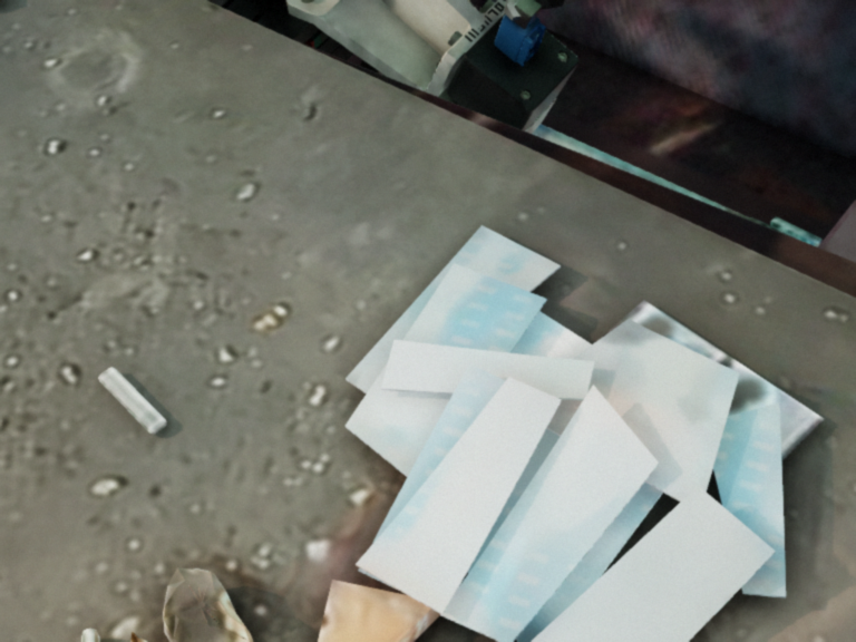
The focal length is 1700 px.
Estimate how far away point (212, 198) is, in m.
0.396
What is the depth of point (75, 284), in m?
0.383
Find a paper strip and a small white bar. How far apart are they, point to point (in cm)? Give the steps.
Paper strip: at (597, 441), depth: about 33.0 cm
Small white bar: at (148, 412), depth: about 35.5 cm
Gap across the image: about 9.2 cm
Depth gap = 35.5 - 33.0 = 2.5 cm
Total distance = sqrt(gap across the image^2 + depth gap^2) = sqrt(9.2^2 + 2.5^2) = 9.5 cm
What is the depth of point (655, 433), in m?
0.334
